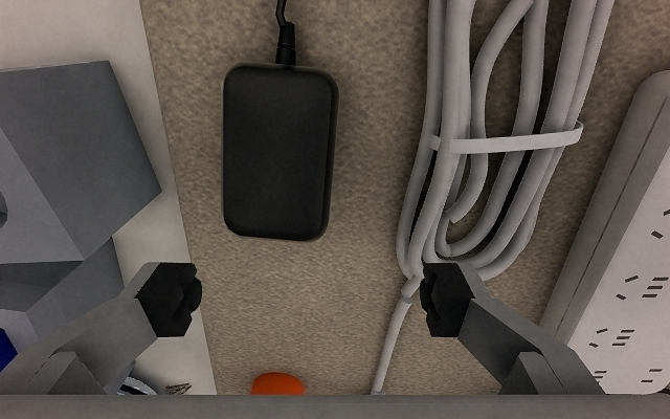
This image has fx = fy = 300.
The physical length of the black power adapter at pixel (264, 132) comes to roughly ninety millimetres.
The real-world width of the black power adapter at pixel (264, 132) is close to forty-eight millimetres.
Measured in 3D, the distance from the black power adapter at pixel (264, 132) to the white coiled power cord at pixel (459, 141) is eighty-four millimetres.
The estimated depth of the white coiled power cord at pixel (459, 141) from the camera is one hundred thirty-two millimetres.
